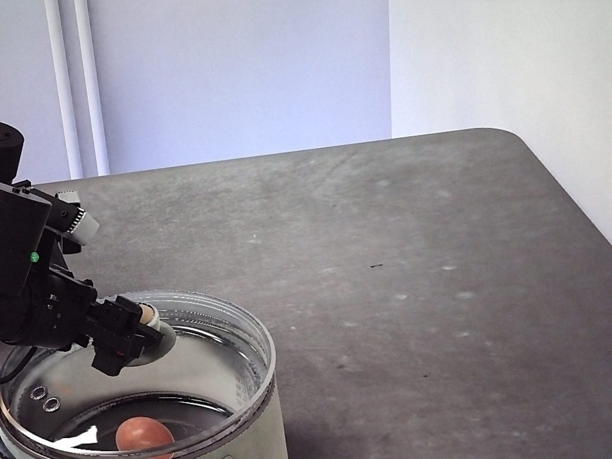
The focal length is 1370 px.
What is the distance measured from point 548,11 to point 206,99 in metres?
0.964

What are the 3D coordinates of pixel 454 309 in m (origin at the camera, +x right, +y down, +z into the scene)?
(0.162, 0.088, 1.501)

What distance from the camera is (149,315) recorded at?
3.755 feet

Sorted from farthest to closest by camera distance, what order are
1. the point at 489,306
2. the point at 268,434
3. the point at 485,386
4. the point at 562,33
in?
the point at 562,33 → the point at 489,306 → the point at 485,386 → the point at 268,434

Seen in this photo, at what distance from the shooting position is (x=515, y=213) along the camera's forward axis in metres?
1.690

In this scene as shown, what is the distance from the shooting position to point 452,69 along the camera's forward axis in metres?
2.179

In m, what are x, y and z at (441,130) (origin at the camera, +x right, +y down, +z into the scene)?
(0.227, -0.166, 2.296)

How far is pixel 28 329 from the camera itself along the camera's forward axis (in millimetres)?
1029

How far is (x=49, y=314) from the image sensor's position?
1.035 meters

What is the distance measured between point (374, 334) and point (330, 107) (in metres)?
1.190

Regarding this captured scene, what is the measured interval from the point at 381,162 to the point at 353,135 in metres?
0.812

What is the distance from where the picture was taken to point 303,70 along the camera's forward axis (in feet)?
8.396

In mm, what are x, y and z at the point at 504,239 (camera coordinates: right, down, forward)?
(236, 12, 1632)

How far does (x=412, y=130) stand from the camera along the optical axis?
249.1cm

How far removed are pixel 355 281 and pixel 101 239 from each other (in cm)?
33.3

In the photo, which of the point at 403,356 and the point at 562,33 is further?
the point at 562,33

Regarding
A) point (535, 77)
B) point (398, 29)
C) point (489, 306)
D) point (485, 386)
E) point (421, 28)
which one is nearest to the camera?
point (485, 386)

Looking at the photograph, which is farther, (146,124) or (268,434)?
(146,124)

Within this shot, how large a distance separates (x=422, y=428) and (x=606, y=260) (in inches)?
15.07

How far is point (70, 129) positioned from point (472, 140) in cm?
90.0

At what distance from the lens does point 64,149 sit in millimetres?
2533

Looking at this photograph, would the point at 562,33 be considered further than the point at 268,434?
Yes

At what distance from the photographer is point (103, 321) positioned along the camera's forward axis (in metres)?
1.067
